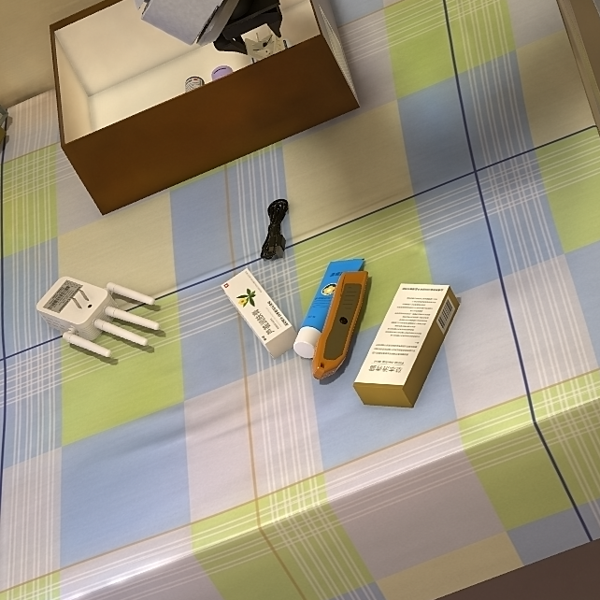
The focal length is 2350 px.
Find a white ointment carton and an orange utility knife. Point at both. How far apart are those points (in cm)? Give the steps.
White ointment carton: at (272, 322), depth ≈ 256.6 cm
Orange utility knife: at (346, 286), depth ≈ 255.7 cm
Gap across the image ≈ 9.0 cm
Depth gap = 256.6 − 255.7 = 0.9 cm
Distance = √(gap across the image² + depth gap²) = √(9.0² + 0.9²) = 9.0 cm
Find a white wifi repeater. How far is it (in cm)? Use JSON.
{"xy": [82, 315], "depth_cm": 269.3}
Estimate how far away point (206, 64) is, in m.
2.98
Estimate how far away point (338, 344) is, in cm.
251.0
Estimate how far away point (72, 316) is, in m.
2.70
